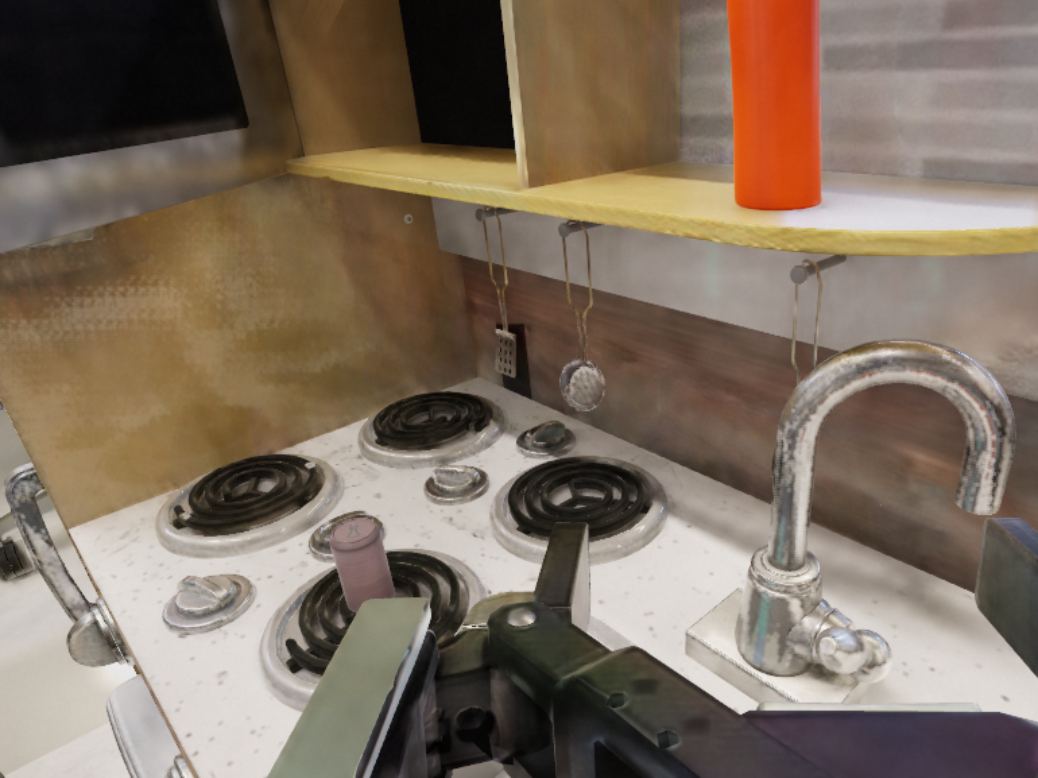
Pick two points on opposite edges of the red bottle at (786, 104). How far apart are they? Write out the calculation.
Real span ≈ 3.4 cm
Edges: (733, 105), (820, 104)
Span in pixels = sqrt((820 - 733)^2 + (105 - 104)^2) = 87 px
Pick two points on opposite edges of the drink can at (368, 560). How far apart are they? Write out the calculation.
Real span ≈ 2.8 cm
Edges: (337, 570), (386, 556)
Span in pixels = sqrt((386 - 337)^2 + (570 - 556)^2) = 51 px
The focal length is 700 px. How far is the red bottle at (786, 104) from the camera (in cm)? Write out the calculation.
Depth = focal length * real span / span in pixels = 700 * 3.4 / 87 = 27.4 cm
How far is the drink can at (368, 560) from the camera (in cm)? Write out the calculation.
Depth = focal length * real span / span in pixels = 700 * 2.8 / 51 = 38.4 cm
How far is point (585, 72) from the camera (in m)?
0.375
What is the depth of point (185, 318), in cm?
55.5
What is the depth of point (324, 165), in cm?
51.6
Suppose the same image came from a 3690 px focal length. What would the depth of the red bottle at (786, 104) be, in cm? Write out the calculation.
Depth = focal length * real span / span in pixels = 3690 * 3.4 / 87 = 144.2 cm
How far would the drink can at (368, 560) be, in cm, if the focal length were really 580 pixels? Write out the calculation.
Depth = focal length * real span / span in pixels = 580 * 2.8 / 51 = 31.8 cm
